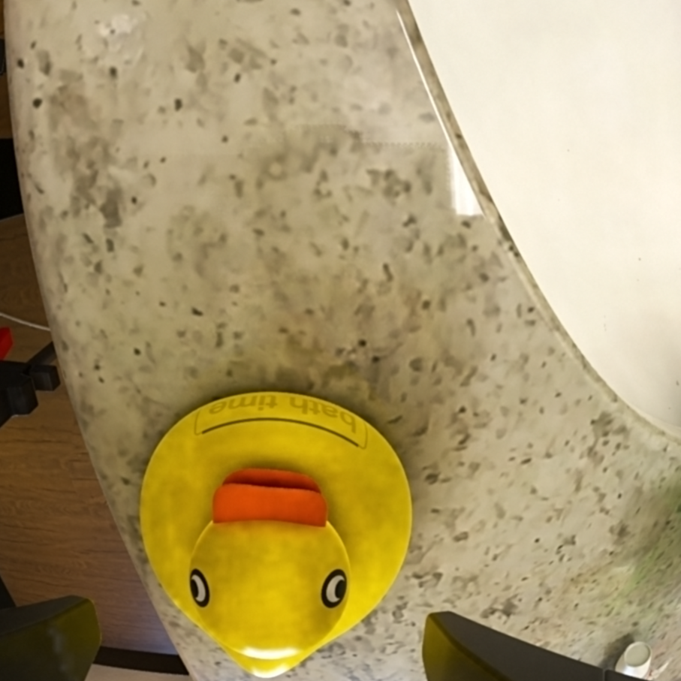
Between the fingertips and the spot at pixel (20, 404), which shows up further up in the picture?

The spot at pixel (20, 404)

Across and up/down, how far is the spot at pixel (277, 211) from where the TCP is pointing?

Right: 0 centimeters / up: 8 centimeters

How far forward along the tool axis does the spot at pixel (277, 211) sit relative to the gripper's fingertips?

Approx. 5 centimeters

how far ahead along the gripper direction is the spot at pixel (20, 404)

Approx. 19 centimeters

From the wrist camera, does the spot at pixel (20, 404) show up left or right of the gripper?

Left

